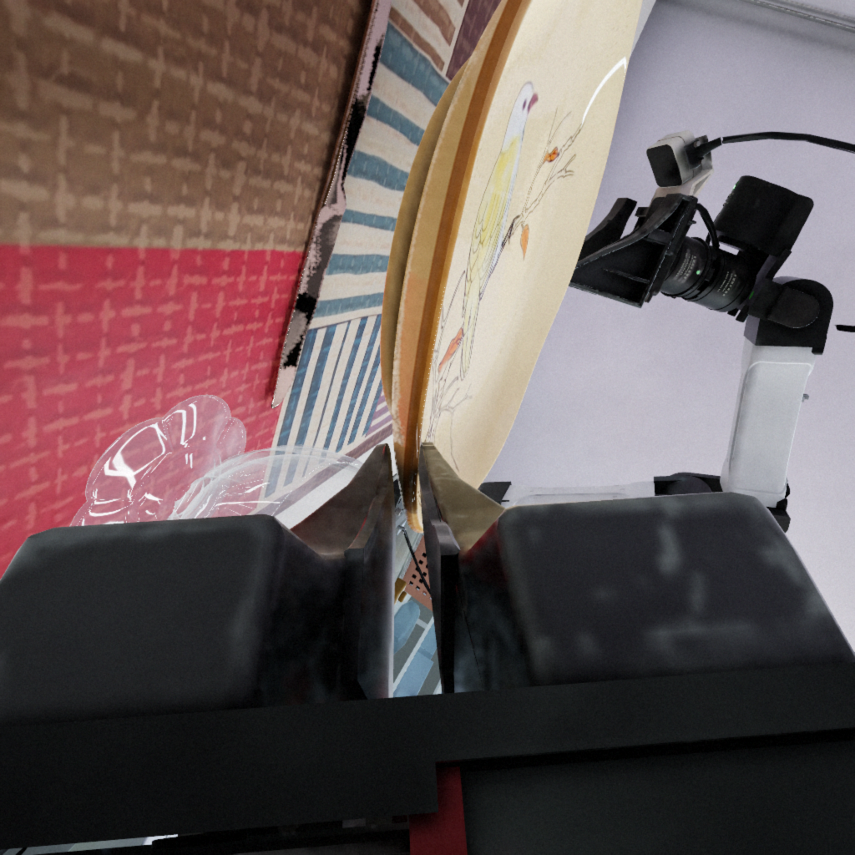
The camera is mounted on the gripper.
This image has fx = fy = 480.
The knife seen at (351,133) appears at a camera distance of 22.3 cm.
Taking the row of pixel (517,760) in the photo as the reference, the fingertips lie above it.
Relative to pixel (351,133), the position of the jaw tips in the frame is lower.
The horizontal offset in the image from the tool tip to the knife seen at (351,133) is 1.7 cm left.
